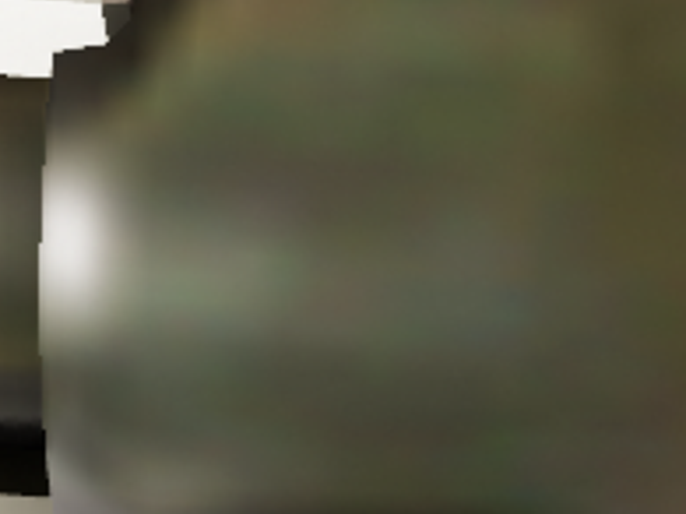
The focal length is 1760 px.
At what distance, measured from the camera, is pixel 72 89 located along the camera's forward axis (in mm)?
47

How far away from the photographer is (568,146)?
1.80 inches

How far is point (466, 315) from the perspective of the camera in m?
0.047

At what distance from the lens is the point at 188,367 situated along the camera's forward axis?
0.155 feet

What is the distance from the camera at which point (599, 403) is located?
0.047 m

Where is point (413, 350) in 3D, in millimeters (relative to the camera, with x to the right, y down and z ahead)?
(2, 2, 47)

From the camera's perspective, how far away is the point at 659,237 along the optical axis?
46mm

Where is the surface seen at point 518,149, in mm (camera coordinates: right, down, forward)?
(5, -3, 46)

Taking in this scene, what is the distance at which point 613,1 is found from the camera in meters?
0.046

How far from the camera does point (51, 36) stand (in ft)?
0.154

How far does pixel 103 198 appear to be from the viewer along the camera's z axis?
0.047 m
